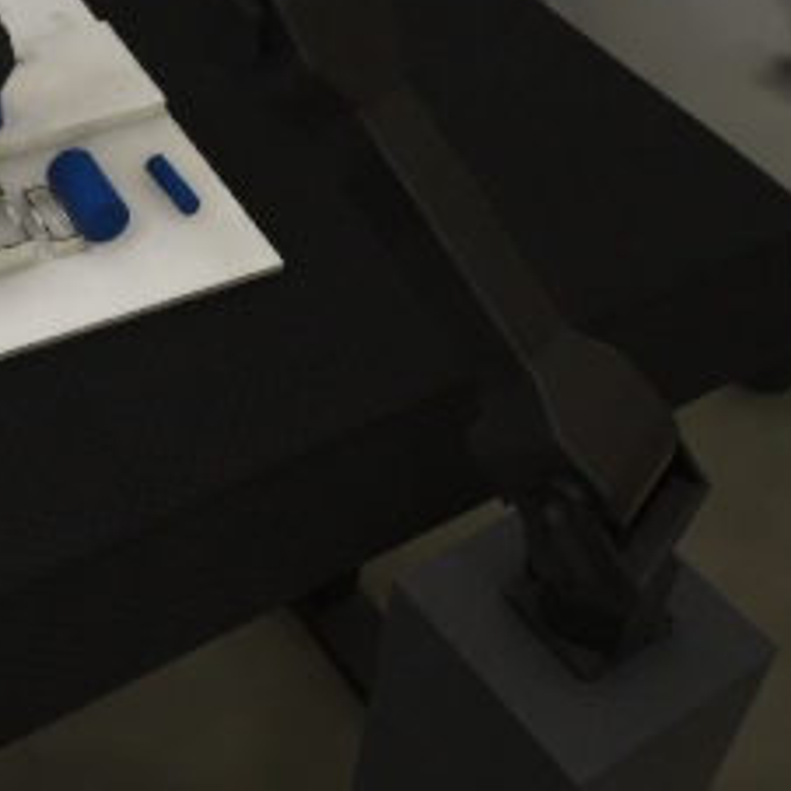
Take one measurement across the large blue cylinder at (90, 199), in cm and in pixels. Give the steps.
Actual span ≈ 6.5 cm
Edge pixels: (60, 154), (115, 237)
Span in the image = √((115 - 60)² + (237 - 154)²) = 100 px
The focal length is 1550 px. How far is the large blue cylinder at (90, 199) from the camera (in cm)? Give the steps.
Depth = focal length · actual span / span in the image = 1550 · 6.5 / 100 = 100.8 cm
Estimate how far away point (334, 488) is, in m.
0.88
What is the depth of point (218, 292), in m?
0.95
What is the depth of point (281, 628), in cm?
166.0
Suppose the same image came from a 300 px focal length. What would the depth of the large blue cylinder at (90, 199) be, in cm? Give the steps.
Depth = focal length · actual span / span in the image = 300 · 6.5 / 100 = 19.5 cm
